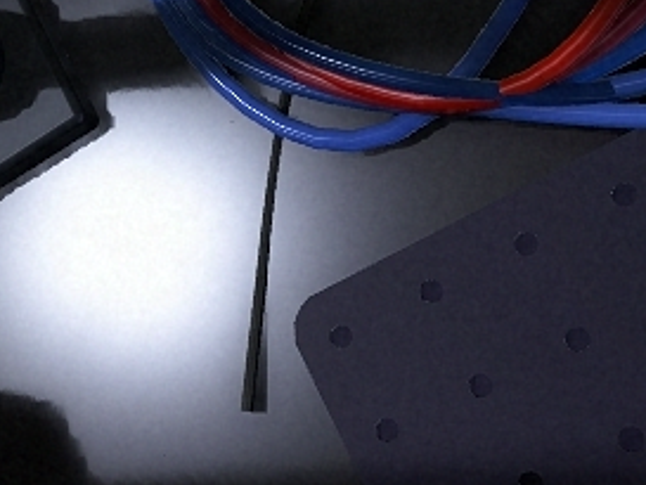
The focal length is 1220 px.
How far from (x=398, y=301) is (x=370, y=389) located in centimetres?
2.3

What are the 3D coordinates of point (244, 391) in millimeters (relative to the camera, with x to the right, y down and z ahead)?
(-21, 39, 321)

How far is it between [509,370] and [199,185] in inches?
3.81

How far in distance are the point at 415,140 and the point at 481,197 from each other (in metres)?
0.023

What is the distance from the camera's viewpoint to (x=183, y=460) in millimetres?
330

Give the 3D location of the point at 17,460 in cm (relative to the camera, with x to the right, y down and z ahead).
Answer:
(-8.7, 6.2, 34.2)

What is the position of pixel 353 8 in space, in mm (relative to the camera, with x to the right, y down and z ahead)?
(8, -63, 325)

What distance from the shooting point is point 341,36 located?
0.326m

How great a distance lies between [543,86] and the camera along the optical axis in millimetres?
292

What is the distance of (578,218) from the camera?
0.297 meters

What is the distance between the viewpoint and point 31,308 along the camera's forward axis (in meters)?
0.343

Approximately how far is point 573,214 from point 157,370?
11.9 centimetres

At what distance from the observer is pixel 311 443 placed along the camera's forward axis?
12.69 inches

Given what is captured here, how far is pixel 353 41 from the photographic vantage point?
1.065ft

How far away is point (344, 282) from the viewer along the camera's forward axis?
12.18 inches

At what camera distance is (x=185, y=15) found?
32.4 centimetres
